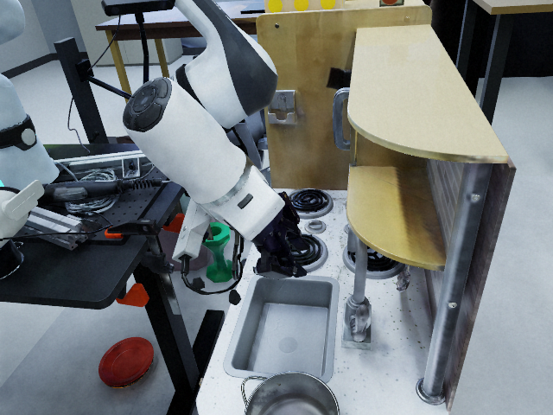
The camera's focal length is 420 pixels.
Question: Can you tell if the tap spout at pixel (359,264) is more than 30 centimetres away from the camera?
Answer: Yes

Question: Can you tell if the red disc at pixel (125,356) is more than 70 centimetres away from the camera?
Answer: Yes

Question: Can you tell if the grey door handle at pixel (336,105) is more than 40 centimetres away from the camera?
Answer: Yes

Question: Can you tell if the spot at (149,96) is more than 21 centimetres away from the camera?
Answer: Yes

Question: Can you tell if the grey cable at pixel (84,206) is more than 39 centimetres away from the camera?
Answer: Yes

